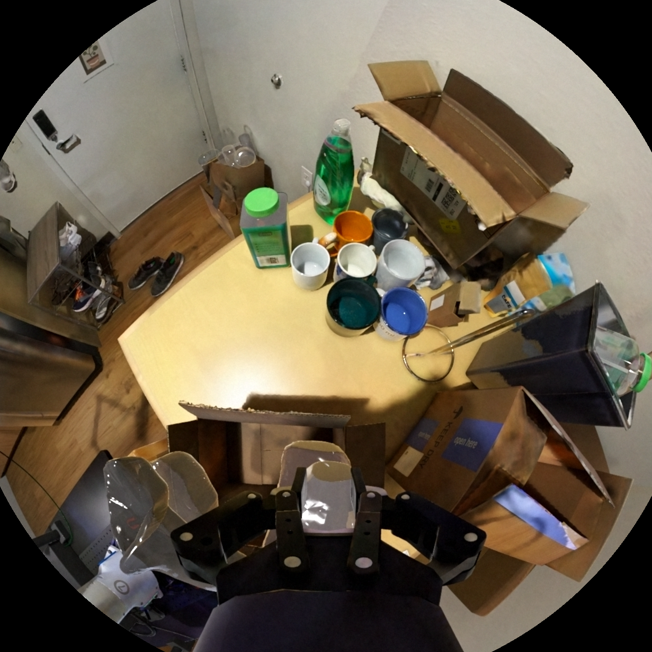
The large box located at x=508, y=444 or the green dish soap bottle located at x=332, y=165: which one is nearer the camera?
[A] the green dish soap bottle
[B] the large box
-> [B] the large box
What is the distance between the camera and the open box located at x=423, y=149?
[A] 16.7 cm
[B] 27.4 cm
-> [B] 27.4 cm
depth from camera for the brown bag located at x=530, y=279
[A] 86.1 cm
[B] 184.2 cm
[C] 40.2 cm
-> [C] 40.2 cm
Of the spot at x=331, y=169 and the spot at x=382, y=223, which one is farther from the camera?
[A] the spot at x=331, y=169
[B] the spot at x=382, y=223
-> [B] the spot at x=382, y=223
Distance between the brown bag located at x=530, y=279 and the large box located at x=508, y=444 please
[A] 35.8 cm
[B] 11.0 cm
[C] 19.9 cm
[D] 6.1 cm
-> [A] 35.8 cm
